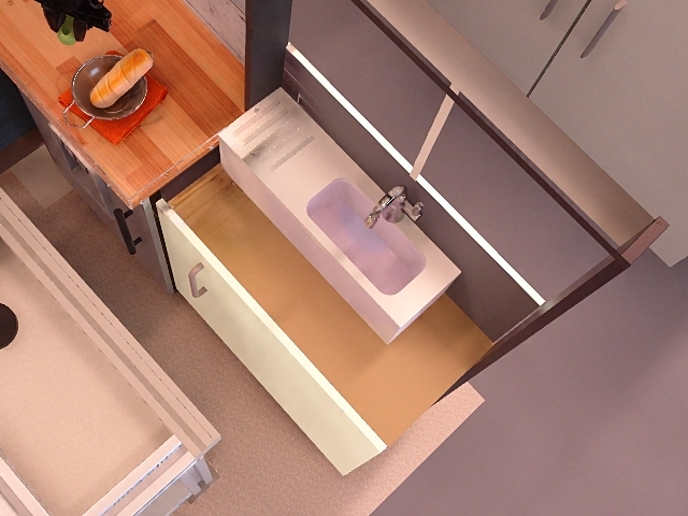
Q: Find the distance between the spot at pixel column 68, row 224 and the camera.
A: 3 feet B: 5 feet
A: B
Q: closer one? the spot at pixel column 521, row 376 / the bread at column 119, row 86
A: the bread at column 119, row 86 B: the spot at pixel column 521, row 376
A: A
Q: When you look at this photo, can you tell me which of the two, the spot at pixel column 405, row 434 or the spot at pixel column 562, row 184, is positioned farther away from the camera that took it?
A: the spot at pixel column 562, row 184 B: the spot at pixel column 405, row 434
A: B
